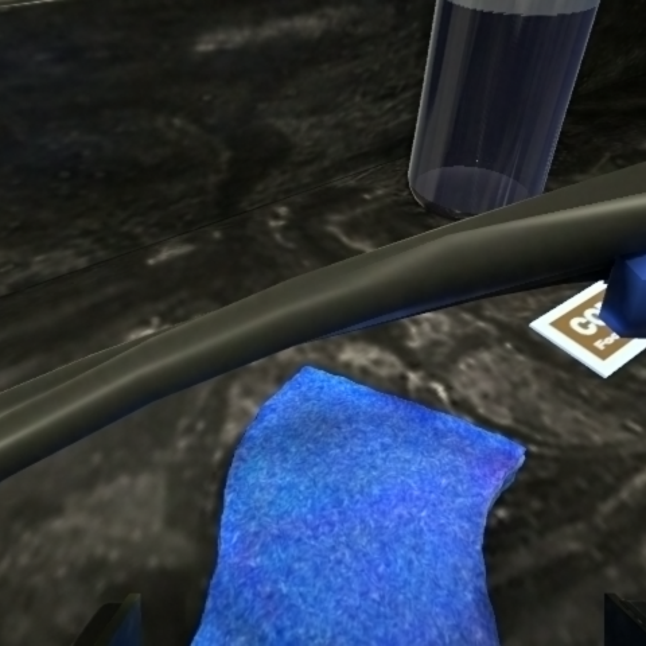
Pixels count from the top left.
**Question:** How much more must the gripper move forward for its fingers to be level with the point at 73,183?
(A) 20.7 cm
(B) 9.8 cm
(C) 43.8 cm
**Answer:** (B)

**Question:** Would a 13 cm advance of the TCP along its approach vector fall short of the point at 617,143?
(A) Yes
(B) No
**Answer:** (A)

**Question:** Before grasping the point at 617,143, what lateral and vertical alignment move is needed?
(A) right 17.7 cm / up 17.0 cm
(B) left 17.7 cm / down 17.0 cm
(C) right 17.7 cm / down 17.0 cm
(D) left 17.7 cm / up 17.0 cm
**Answer:** (A)

